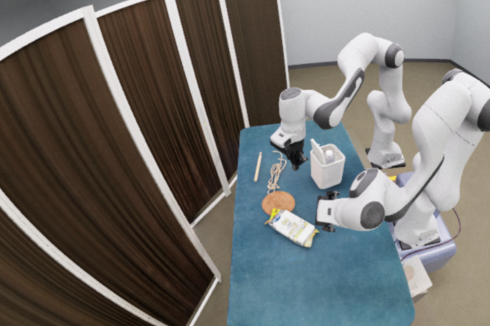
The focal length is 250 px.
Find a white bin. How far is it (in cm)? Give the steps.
Position in the image: (334, 173)
Edge pixels: (327, 144), (327, 187)
Apparent size = 187 - 144 = 43 px
Actual size ≈ 21.5 cm
Distance from the camera = focal length × actual size / apparent size = 250 × 21.5 / 43 = 125.0 cm
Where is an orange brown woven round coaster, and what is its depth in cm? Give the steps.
Position in the image: (283, 202)
Edge pixels: (262, 205), (294, 199)
Apparent size = √((294 - 262)² + (205 - 199)²) = 33 px
Actual size ≈ 15.9 cm
Distance from the camera = focal length × actual size / apparent size = 250 × 15.9 / 33 = 120.5 cm
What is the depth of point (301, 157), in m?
0.919
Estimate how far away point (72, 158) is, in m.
0.605
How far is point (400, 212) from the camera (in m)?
0.576
